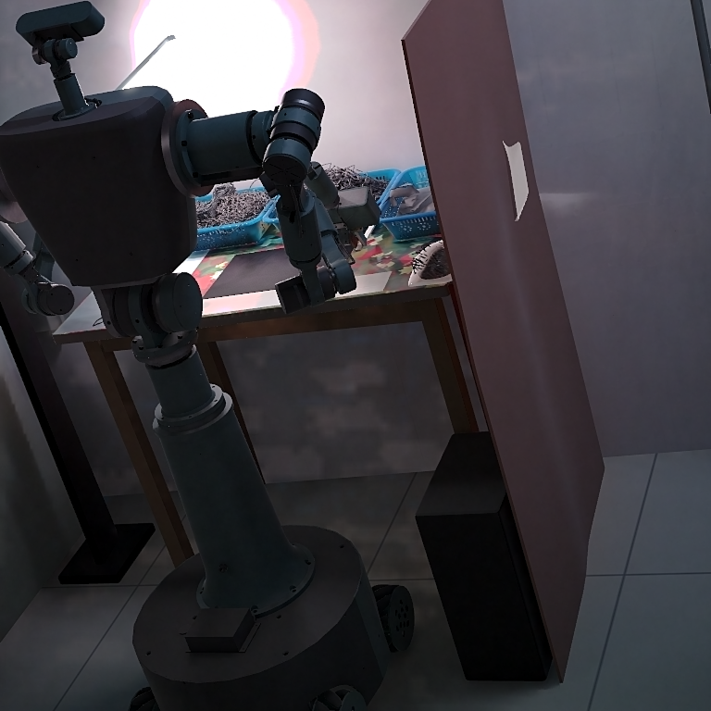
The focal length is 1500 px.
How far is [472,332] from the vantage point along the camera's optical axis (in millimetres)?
2588

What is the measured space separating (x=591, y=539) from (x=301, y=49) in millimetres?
1248

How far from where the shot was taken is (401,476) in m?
3.735

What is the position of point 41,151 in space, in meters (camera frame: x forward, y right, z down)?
(2.541, -0.534, -0.347)

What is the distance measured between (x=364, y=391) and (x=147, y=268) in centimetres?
114.4

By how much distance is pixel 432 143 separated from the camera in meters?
2.446

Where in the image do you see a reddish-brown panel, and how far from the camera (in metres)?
(518, 394), 2.830 metres

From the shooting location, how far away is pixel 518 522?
273.8cm

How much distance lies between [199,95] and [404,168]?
0.498 meters

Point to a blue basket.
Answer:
[254,227]

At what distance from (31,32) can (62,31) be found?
57 millimetres

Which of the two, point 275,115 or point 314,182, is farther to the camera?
point 314,182

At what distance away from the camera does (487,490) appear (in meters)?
2.813

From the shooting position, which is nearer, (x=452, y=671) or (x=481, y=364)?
(x=481, y=364)

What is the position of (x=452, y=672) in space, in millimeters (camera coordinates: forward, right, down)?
(3024, 196, 641)

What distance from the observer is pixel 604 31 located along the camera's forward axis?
3.064m

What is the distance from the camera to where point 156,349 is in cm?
272.7

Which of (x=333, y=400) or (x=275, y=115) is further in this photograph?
(x=333, y=400)

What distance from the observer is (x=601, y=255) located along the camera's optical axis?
130.17 inches
